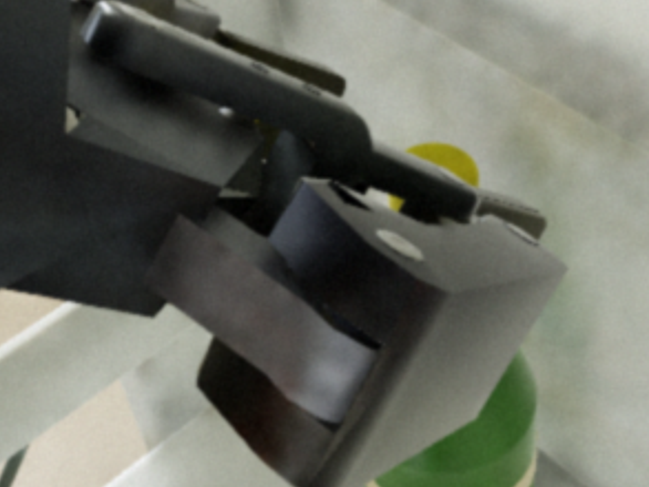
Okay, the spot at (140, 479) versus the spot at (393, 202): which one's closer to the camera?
The spot at (393, 202), it seems.
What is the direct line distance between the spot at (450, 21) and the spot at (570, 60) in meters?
approx 0.023 m
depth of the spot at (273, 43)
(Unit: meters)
Around 0.299 m.
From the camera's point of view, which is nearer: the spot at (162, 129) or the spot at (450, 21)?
Closer: the spot at (162, 129)
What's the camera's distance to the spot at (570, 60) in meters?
The spot at (570, 60) sits about 0.156 m away.
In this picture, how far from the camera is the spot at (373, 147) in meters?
The depth is 0.165 m.
